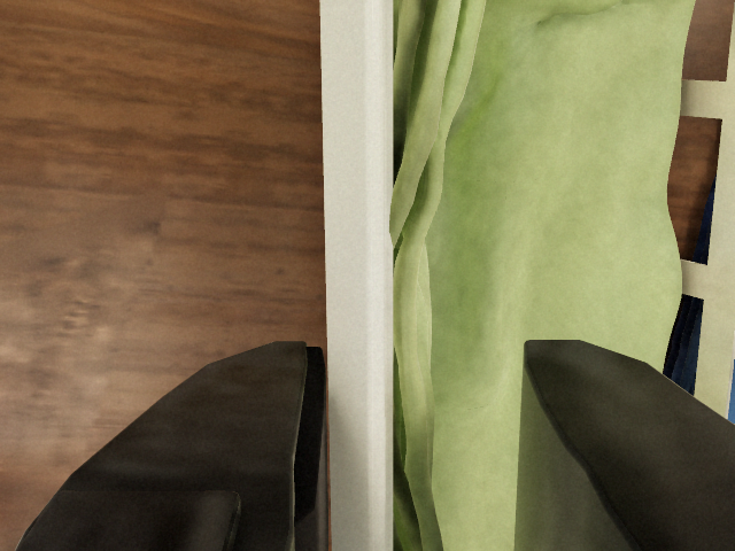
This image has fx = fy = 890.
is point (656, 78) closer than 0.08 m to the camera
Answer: No.
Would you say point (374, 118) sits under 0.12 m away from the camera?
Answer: Yes.
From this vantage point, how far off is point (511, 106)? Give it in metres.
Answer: 0.126 m.
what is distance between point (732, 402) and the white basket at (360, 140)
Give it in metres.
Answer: 0.134 m.
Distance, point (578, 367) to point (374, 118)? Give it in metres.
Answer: 0.033 m.
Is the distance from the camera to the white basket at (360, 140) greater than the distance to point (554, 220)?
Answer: No.
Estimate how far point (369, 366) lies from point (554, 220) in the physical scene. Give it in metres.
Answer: 0.077 m.
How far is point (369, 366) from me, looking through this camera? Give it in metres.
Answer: 0.072 m.
